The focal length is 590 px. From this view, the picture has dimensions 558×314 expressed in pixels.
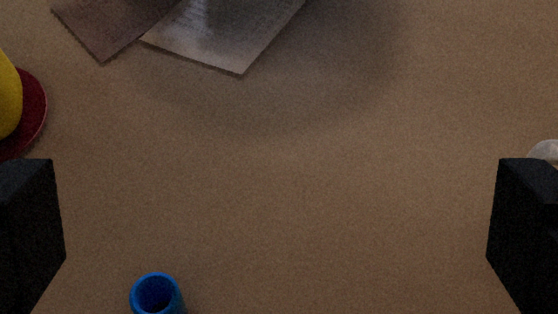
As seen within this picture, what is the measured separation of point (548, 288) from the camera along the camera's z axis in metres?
0.078

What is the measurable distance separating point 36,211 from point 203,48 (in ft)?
1.198

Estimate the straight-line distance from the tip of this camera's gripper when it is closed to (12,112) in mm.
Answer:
335

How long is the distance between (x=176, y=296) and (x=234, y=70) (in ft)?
0.606

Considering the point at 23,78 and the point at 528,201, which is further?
the point at 23,78

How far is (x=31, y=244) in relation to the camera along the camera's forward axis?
0.283 ft

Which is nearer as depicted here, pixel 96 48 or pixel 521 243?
pixel 521 243

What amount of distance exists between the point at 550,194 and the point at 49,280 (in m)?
0.075

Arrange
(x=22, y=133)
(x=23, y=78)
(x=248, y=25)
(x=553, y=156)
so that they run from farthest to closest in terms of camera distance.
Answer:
(x=248, y=25), (x=23, y=78), (x=22, y=133), (x=553, y=156)

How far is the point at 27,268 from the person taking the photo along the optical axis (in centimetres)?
8.5

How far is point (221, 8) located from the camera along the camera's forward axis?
0.463 metres

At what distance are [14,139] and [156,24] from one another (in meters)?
0.134

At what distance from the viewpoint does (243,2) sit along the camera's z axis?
46.7 centimetres

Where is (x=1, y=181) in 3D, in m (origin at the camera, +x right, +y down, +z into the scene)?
(-0.040, 0.004, 0.085)

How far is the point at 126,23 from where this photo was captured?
0.455m

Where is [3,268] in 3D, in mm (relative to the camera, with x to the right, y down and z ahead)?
(-37, 15, 79)

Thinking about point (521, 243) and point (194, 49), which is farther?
point (194, 49)

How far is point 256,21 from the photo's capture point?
456 mm

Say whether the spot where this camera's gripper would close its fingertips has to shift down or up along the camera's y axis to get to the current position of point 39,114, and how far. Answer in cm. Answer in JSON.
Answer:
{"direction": "up", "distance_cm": 3.8}

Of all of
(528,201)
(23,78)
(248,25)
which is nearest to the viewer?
(528,201)

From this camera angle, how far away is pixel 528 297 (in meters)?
0.084

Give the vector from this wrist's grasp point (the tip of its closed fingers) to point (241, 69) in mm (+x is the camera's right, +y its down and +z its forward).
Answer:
(-27, -72, 333)

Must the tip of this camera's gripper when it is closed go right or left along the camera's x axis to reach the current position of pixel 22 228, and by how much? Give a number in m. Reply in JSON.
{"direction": "left", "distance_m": 0.036}

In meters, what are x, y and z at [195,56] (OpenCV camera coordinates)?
(-0.062, -0.074, 0.437)

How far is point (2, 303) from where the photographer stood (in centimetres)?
7.8

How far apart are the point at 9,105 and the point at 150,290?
0.519ft
